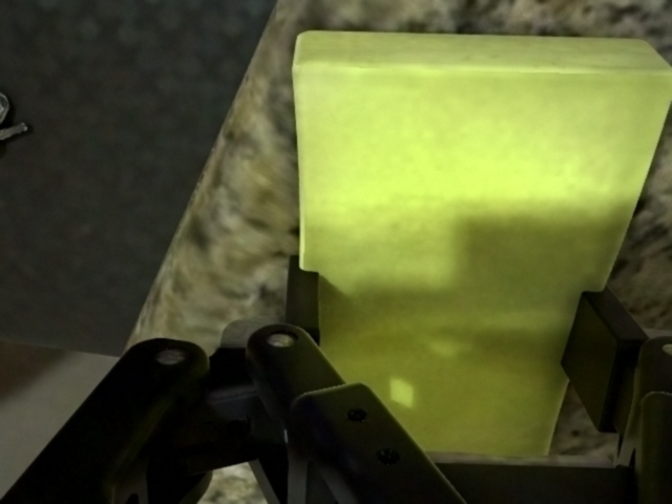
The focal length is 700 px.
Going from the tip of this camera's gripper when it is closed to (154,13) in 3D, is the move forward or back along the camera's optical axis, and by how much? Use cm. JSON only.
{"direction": "forward", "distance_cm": 30.0}

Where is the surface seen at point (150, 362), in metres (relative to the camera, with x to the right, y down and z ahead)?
(-0.030, 0.018, 0.114)

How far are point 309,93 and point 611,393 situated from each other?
0.082m

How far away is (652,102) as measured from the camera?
0.422 feet

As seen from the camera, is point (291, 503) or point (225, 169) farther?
point (225, 169)

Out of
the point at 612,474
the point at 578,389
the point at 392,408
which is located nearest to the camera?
the point at 612,474

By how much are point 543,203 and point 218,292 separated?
0.285 feet

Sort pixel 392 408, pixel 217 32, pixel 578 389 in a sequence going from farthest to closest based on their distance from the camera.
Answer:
pixel 217 32 > pixel 392 408 > pixel 578 389

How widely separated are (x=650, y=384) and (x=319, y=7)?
0.312 feet

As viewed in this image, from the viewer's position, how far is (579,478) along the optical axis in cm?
9.7

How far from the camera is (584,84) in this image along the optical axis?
0.127 m

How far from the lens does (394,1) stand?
0.456ft

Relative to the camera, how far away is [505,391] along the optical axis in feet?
0.562

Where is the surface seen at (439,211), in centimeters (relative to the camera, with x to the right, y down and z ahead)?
(2.1, -0.8, 14.4)

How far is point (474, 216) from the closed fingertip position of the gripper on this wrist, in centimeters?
3.4

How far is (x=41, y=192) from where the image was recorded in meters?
0.547

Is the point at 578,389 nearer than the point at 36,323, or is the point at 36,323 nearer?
the point at 578,389

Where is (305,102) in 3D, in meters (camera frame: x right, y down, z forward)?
(-0.006, -0.028, 0.131)

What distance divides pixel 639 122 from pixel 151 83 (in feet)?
1.399

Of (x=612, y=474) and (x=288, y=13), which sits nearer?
(x=612, y=474)

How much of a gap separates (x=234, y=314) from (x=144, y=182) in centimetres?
38.7

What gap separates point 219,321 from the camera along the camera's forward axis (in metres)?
0.189

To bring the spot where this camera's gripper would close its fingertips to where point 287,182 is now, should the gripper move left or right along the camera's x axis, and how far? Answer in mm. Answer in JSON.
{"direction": "left", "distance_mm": 36}

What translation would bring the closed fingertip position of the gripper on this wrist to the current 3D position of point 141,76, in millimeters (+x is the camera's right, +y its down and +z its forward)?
(-163, -134, 323)

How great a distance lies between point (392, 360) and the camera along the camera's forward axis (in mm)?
168

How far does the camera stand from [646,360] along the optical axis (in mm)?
122

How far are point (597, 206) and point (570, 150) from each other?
0.047 feet
